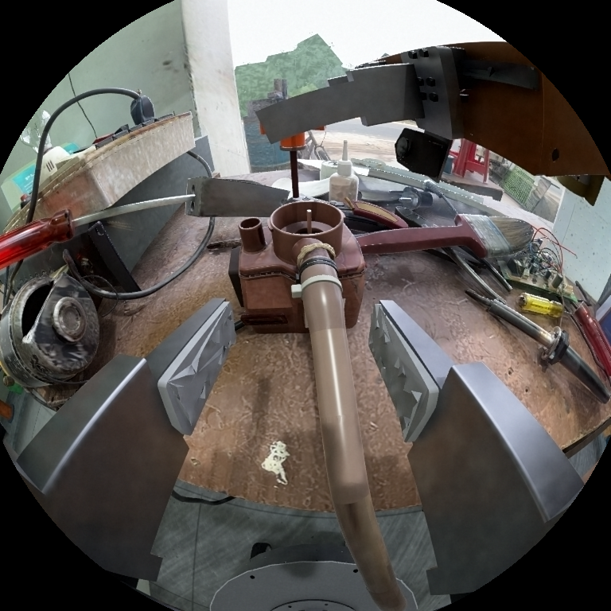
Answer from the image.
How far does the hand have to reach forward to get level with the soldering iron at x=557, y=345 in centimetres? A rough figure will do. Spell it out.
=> three centimetres
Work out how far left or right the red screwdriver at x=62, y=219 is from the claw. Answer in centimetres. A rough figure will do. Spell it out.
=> left by nineteen centimetres
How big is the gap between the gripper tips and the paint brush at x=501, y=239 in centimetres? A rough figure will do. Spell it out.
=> twenty-five centimetres
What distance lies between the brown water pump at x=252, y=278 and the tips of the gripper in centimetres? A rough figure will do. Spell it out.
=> eight centimetres
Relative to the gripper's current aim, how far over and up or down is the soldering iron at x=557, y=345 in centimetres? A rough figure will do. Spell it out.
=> right by twenty-two centimetres, then down by four centimetres
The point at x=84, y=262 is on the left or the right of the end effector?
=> left
